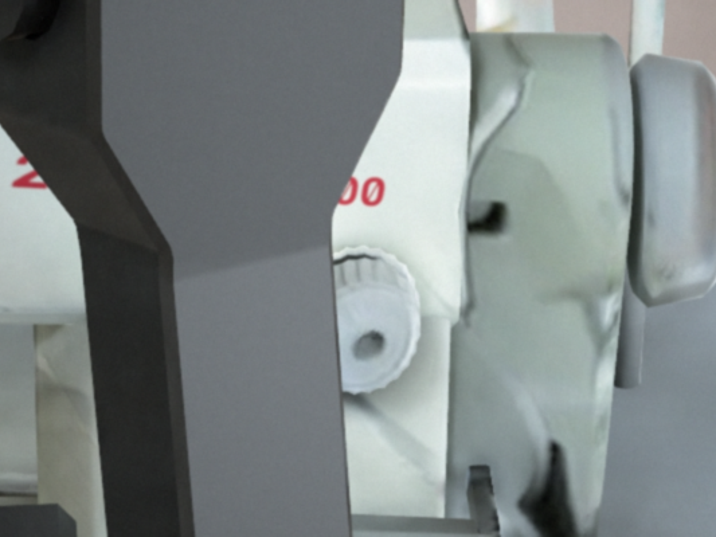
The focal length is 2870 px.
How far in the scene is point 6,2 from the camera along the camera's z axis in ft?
1.691

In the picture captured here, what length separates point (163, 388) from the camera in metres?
0.543

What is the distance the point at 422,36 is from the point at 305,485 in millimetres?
385

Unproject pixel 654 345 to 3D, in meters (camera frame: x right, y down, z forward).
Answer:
(0.134, 0.035, 1.289)

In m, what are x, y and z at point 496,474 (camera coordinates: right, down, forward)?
(0.048, 0.071, 0.985)

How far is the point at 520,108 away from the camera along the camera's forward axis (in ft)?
3.071

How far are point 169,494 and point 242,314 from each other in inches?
1.48

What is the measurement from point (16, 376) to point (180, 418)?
71.2 cm

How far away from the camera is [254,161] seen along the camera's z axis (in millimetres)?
535

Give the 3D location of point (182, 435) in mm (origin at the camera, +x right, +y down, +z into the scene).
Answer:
(-33, 32, 543)

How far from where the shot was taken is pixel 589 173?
93.3 centimetres

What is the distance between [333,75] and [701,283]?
1.451 ft

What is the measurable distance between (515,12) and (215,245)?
0.708 m

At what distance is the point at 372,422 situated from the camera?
3.181 feet

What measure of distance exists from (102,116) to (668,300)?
482mm

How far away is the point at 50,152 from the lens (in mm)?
539

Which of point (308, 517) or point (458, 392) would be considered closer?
point (308, 517)

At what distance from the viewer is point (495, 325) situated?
956mm

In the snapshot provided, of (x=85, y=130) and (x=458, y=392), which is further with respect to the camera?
(x=458, y=392)

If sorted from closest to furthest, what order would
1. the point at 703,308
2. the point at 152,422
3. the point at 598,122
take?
the point at 152,422
the point at 598,122
the point at 703,308

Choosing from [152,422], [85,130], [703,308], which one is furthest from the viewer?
[703,308]

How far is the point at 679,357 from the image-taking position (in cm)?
127.7

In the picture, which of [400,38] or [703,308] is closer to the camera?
[400,38]
